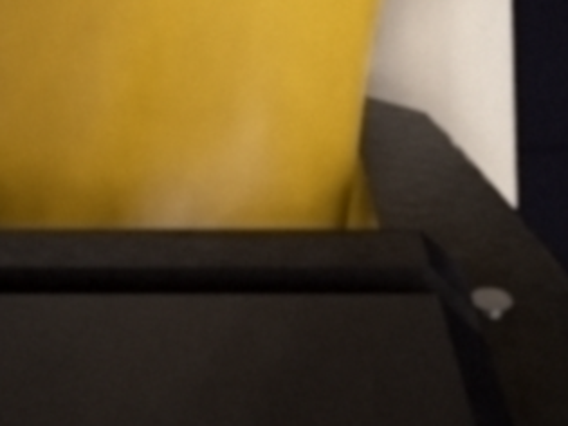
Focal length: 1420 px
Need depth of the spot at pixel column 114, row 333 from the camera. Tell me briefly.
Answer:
Its depth is about 51 millimeters.
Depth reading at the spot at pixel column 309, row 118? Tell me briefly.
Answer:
Approximately 103 millimeters.
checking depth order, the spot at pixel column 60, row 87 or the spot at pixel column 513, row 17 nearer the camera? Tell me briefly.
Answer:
That would be the spot at pixel column 60, row 87.
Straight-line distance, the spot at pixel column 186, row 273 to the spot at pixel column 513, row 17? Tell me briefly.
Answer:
The distance is about 647 millimeters.
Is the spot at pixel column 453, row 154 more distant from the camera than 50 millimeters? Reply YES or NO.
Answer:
YES
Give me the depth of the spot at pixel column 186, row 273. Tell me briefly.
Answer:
Its depth is about 55 millimeters.
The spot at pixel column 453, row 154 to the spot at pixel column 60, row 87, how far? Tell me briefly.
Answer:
32 millimeters
